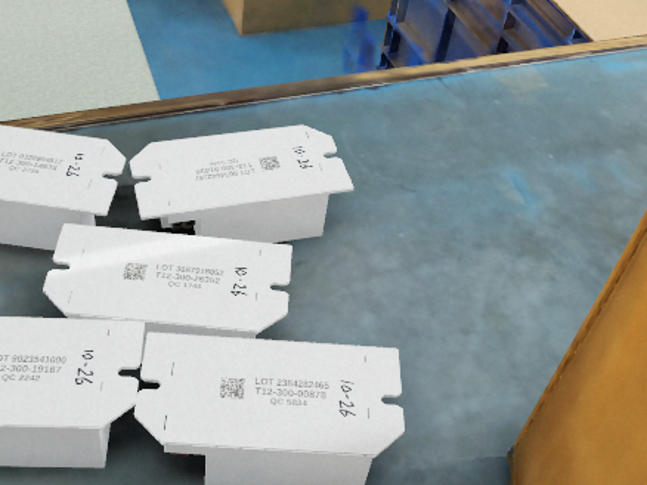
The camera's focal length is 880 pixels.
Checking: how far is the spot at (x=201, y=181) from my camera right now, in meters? ~0.337m
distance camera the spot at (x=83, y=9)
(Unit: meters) ~0.861m
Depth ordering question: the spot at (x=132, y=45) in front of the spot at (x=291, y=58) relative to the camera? yep
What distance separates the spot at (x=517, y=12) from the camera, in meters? ~0.911m
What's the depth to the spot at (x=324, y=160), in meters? ~0.352m
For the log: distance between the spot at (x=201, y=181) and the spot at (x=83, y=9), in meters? ~0.596m
